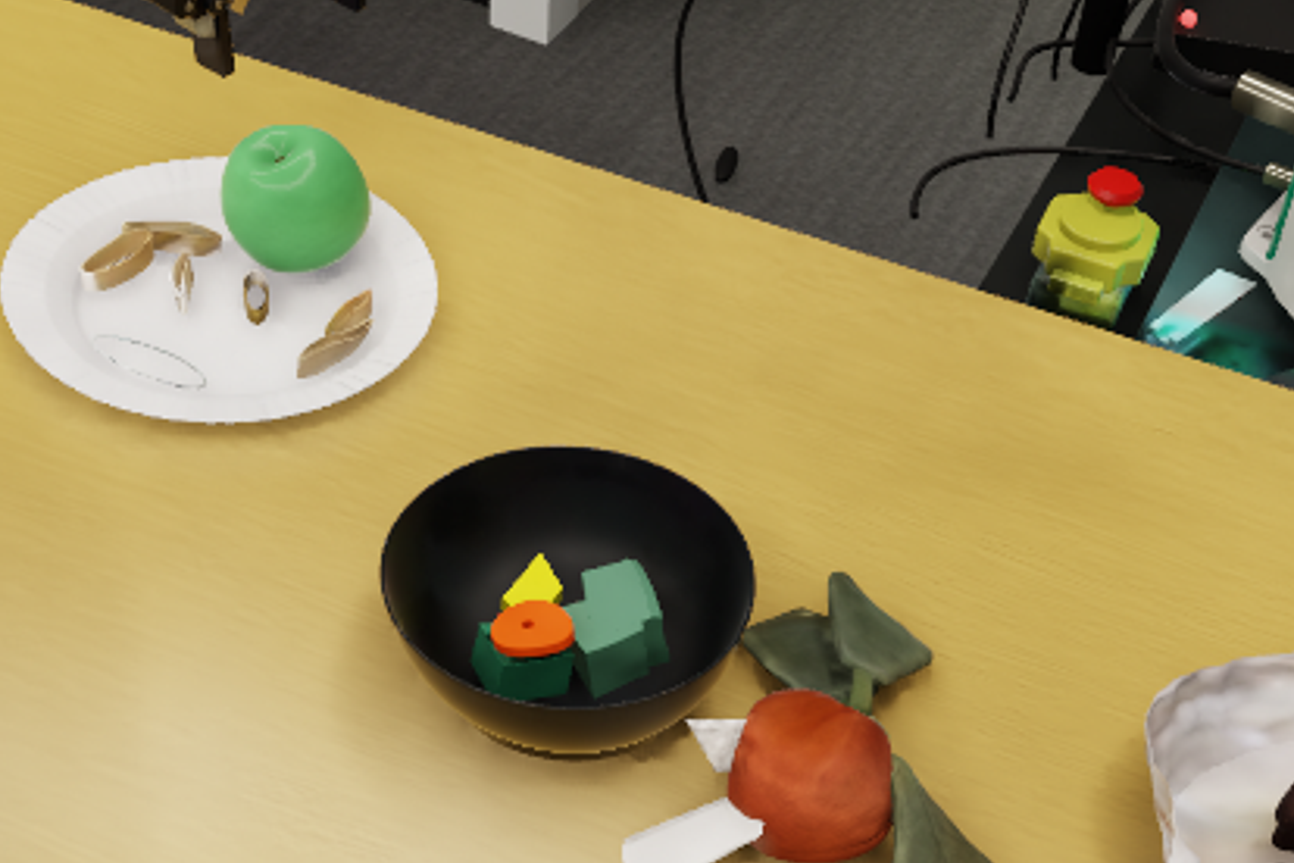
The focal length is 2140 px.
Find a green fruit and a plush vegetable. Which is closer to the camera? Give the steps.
Green fruit: at (273, 204), depth ≈ 114.5 cm
Plush vegetable: at (829, 805), depth ≈ 93.0 cm
Depths: 93.0 < 114.5
Closer to the camera: plush vegetable
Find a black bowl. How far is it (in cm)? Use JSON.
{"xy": [492, 495], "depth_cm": 103.9}
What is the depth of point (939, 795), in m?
1.012
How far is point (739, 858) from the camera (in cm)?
97.0
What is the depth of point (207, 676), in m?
0.995
